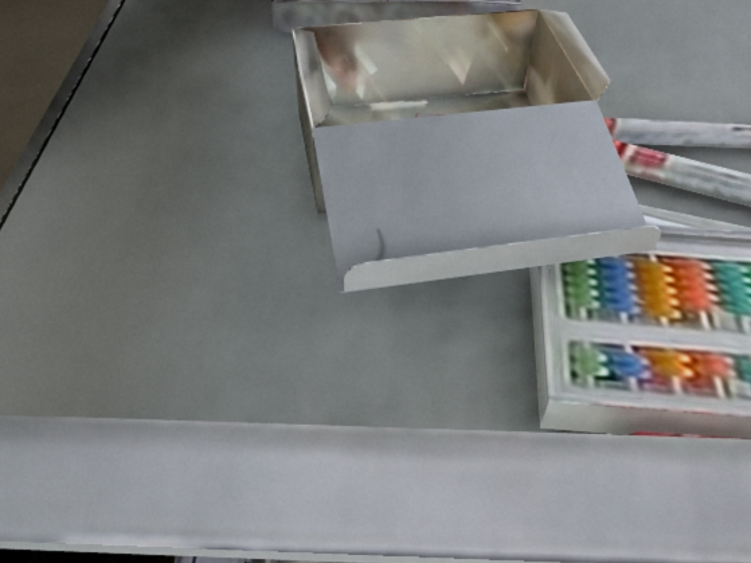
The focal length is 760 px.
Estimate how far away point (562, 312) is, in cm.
32.8
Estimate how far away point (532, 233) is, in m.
0.328
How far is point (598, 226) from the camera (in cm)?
33.3
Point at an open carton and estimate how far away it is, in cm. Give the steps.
Location: (559, 183)
Edges: (307, 161), (604, 121)
Size in pixels = sqrt((604 - 307)^2 + (161 - 121)^2) = 300 px
True size ≈ 14.2 cm
Depth = focal length * true size / size in pixels = 760 * 14.2 / 300 = 36.0 cm
